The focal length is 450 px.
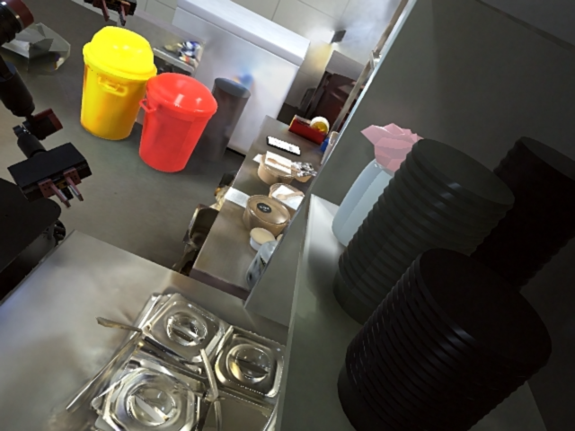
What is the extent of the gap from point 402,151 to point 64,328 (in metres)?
0.719

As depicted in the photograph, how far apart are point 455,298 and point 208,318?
70.4 centimetres

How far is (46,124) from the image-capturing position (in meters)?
1.090

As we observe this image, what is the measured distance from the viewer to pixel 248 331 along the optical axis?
3.481 feet

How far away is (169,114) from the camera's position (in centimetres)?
262.2

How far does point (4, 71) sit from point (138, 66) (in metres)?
1.872

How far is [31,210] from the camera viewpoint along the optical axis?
176.0 centimetres

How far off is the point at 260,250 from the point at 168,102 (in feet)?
5.593

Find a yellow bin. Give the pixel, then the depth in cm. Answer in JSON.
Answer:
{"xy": [107, 83], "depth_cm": 266.1}

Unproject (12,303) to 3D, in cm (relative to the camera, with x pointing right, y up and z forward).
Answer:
(-53.6, -17.1, 88.2)

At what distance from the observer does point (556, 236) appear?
67.4 cm

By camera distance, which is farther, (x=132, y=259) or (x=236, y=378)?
(x=132, y=259)

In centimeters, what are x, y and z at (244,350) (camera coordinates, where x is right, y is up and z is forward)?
(-9.6, -30.5, 102.3)

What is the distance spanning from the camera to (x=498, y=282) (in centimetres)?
51.6

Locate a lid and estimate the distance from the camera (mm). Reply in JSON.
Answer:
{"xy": [147, 399], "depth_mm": 858}

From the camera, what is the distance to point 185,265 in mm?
1484

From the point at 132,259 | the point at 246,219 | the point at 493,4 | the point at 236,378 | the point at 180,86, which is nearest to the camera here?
the point at 493,4

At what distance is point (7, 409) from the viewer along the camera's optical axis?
0.737 metres

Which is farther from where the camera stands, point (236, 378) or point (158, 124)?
point (158, 124)
